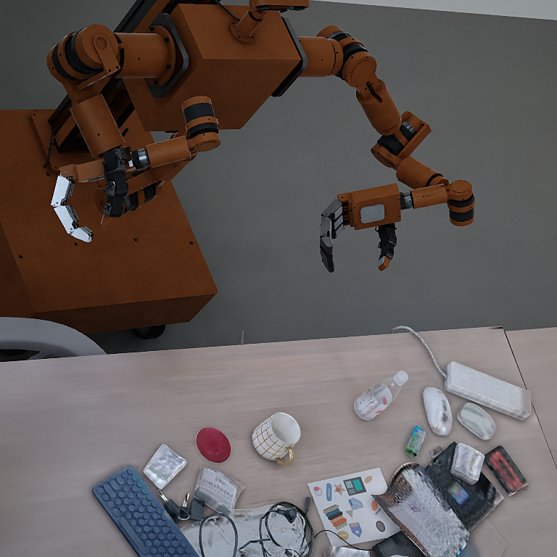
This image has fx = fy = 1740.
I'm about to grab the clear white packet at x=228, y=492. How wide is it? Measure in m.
Roughly 0.10 meters.
